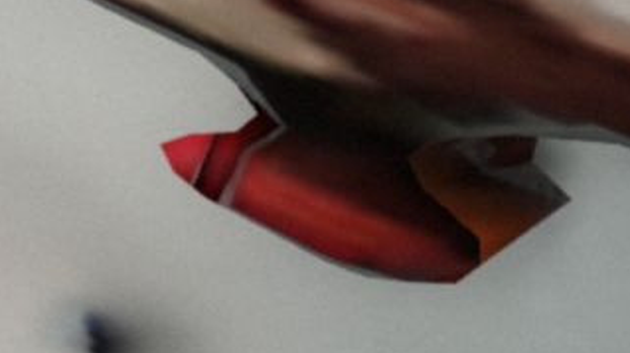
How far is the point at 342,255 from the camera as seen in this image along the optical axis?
0.872 ft

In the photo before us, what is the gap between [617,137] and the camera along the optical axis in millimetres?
243

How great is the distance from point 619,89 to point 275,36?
5.5cm

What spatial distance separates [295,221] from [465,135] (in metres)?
0.035

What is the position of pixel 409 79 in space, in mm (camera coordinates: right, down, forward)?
(15, -15, 235)

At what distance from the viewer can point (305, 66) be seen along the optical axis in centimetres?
23.6

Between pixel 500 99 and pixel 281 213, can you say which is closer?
pixel 500 99

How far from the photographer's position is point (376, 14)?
0.223 meters

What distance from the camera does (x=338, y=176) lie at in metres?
0.256

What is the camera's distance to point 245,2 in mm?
225

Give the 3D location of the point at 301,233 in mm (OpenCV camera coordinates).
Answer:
(-2, 10, 263)

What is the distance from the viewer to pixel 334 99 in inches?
9.54

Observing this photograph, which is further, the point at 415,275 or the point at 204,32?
the point at 415,275

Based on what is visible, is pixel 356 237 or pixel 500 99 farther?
pixel 356 237

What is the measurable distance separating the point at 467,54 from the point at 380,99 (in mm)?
20

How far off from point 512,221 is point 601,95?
0.045 m

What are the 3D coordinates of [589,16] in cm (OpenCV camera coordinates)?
(4.1, -2.4, 21.9)

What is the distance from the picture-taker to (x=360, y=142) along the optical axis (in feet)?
0.824

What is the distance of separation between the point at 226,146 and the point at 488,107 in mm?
48

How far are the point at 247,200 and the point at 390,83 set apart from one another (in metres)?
0.039

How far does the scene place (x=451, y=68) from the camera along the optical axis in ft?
0.758
